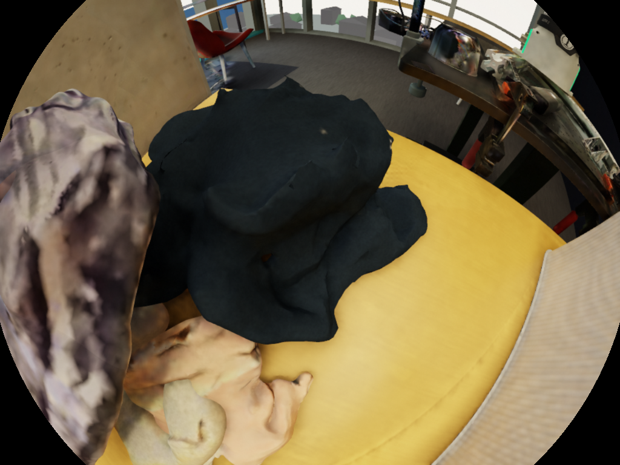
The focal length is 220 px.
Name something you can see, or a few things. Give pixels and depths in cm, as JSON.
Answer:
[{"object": "dark blue shirt", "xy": [241, 179], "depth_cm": 9.1}, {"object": "shiny cup", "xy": [463, 56], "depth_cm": 19.1}]

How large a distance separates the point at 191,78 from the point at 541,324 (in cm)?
60.7

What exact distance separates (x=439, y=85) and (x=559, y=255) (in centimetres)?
27.3

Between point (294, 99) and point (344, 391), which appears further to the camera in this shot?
point (344, 391)

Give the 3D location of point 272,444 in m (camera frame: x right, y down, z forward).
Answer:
(-0.028, 0.157, 0.111)

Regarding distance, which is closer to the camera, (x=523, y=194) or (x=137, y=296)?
(x=137, y=296)

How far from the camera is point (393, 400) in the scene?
144mm

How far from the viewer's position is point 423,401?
0.14 m

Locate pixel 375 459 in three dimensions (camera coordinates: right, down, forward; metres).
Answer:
(0.058, 0.202, 0.117)

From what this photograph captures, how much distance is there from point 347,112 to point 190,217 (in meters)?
0.12

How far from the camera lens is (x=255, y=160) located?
0.10 m

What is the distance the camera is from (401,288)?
0.19 m

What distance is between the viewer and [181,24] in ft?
0.65

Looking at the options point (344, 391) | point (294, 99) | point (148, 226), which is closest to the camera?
point (148, 226)

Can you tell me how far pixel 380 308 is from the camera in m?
0.18

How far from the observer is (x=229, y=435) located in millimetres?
113

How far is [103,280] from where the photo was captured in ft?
0.19

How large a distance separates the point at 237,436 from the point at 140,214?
169mm
